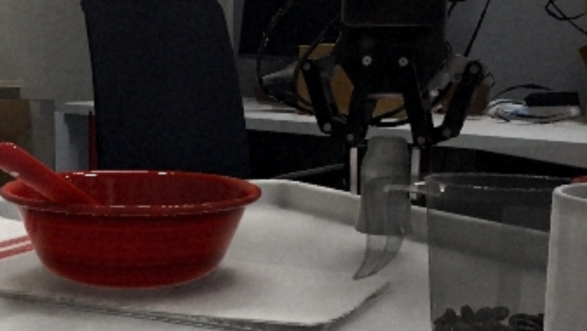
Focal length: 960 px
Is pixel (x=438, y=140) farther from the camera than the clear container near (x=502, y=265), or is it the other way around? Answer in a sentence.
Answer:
Pixel (x=438, y=140) is further.
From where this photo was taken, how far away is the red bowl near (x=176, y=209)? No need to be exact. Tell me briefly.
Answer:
Maybe 0.5 meters.
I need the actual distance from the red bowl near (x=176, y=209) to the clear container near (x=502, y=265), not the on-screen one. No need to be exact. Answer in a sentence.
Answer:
It comes to 0.2 meters.
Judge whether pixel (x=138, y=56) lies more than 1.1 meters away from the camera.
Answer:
Yep.
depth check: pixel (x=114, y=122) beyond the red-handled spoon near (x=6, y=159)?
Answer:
Yep.
